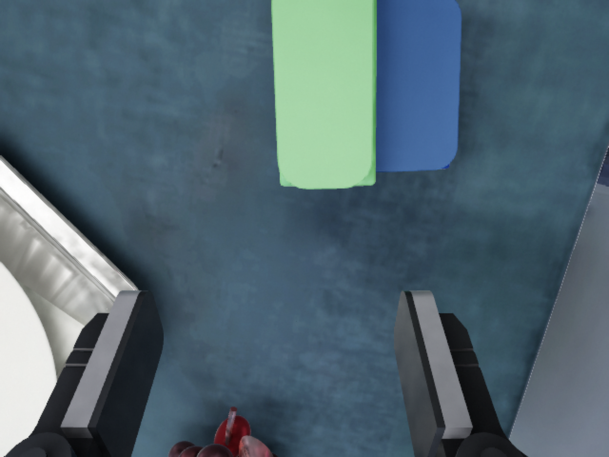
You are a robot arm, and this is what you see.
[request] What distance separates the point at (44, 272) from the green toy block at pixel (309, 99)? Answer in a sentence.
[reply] That's roughly 197 millimeters.
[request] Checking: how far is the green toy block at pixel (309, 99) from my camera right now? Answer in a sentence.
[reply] I'd estimate 133 millimeters.
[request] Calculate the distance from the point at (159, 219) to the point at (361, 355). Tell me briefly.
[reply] Roughly 130 millimeters in a straight line.
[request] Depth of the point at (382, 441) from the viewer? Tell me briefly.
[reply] Roughly 269 millimeters from the viewpoint.
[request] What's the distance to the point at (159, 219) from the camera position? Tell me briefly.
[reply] Depth: 245 millimeters.
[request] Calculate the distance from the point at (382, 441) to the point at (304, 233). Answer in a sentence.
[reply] I get 129 millimeters.
